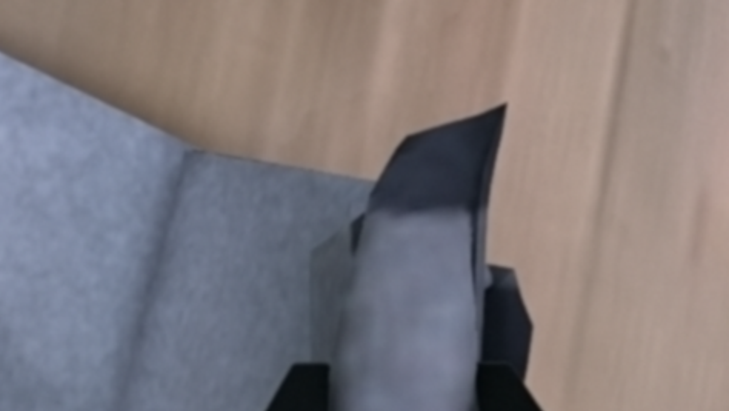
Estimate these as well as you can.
Can you tell me which is farther away, the surface at (691, 373) or the surface at (431, 90)?
Answer:
surface at (691, 373)
Can you tell me which is farther away, the surface at (634, 71) or the surface at (334, 70)?
Answer:
surface at (634, 71)
Can you tell me which is farther away, the surface at (323, 388) or the surface at (319, 330)?
Answer:
surface at (319, 330)
Checking: how far is the surface at (634, 71) from the surface at (431, 90) in millimetres? Digits only.
Answer:
80
Depth to the surface at (193, 74), please. [millimetres] Digits only.
Answer:
362
Estimate the true distance between the surface at (691, 373) and the surface at (323, 388). [millimetres] Digits only.
Answer:
353
In the actual world, the surface at (193, 74) is how far from the surface at (334, 70) in millimetres? Digits only.
Answer:
42
